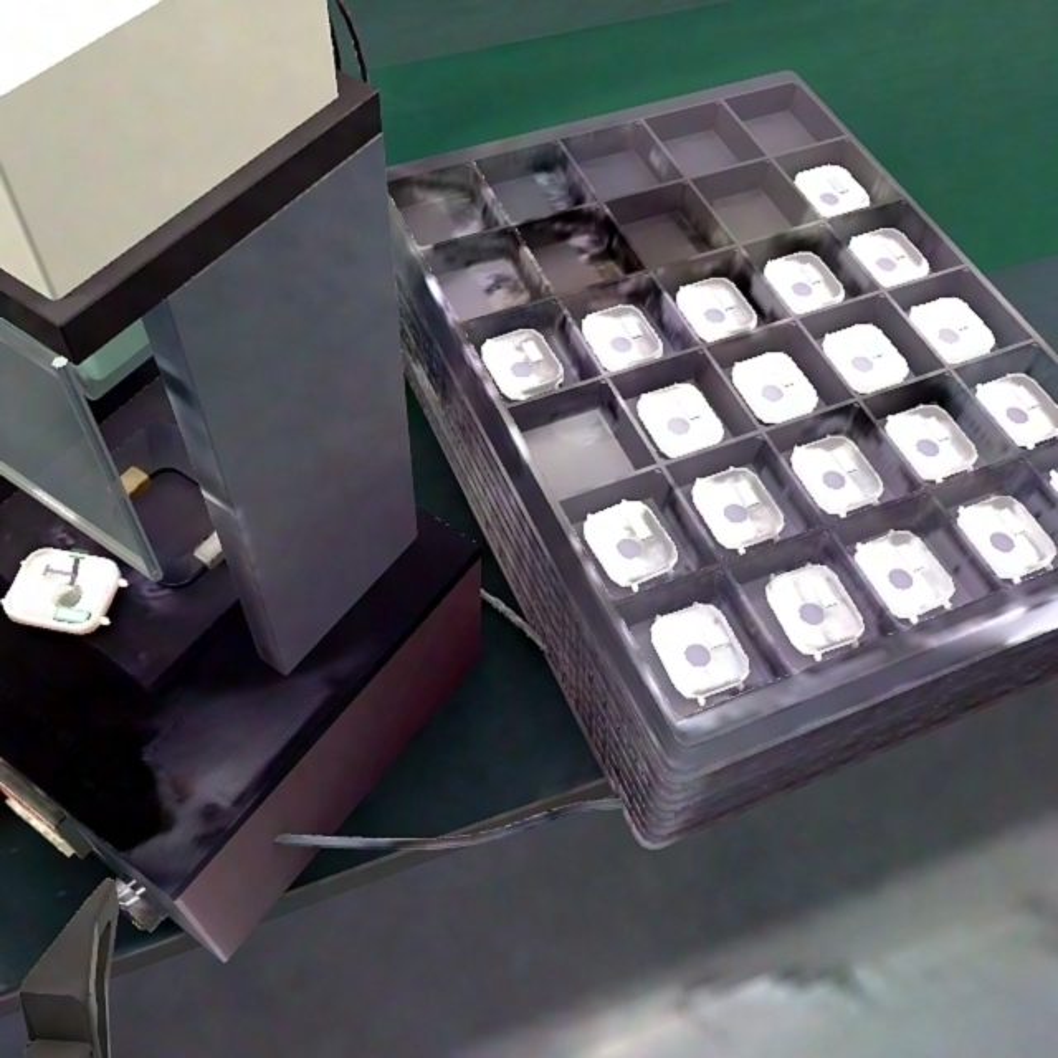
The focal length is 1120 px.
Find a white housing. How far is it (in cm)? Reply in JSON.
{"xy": [526, 372], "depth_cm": 65.9}
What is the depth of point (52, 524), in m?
0.551
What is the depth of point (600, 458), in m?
0.626
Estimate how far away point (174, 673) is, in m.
0.517
